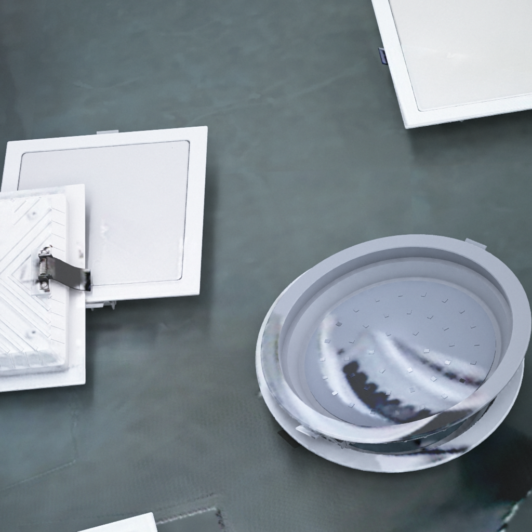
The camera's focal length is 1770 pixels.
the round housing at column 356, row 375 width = 17 centimetres
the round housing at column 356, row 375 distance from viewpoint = 112 centimetres
